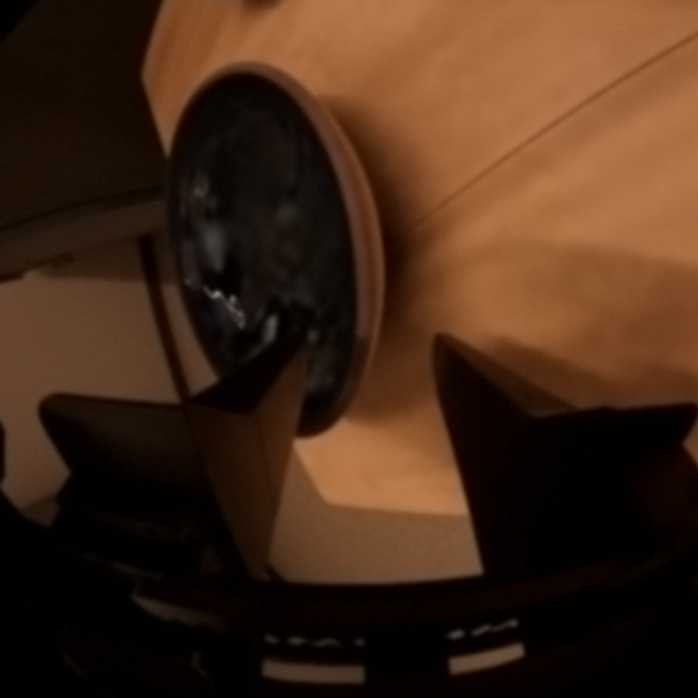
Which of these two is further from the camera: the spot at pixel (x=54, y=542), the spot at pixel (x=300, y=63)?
the spot at pixel (x=300, y=63)
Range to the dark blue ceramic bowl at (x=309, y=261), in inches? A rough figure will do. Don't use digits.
seven inches
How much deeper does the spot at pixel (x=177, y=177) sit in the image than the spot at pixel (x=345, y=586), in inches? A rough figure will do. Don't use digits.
six inches
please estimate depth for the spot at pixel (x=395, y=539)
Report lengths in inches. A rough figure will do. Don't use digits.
forty-three inches
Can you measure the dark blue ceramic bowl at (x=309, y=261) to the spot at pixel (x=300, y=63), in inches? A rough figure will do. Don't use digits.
five inches
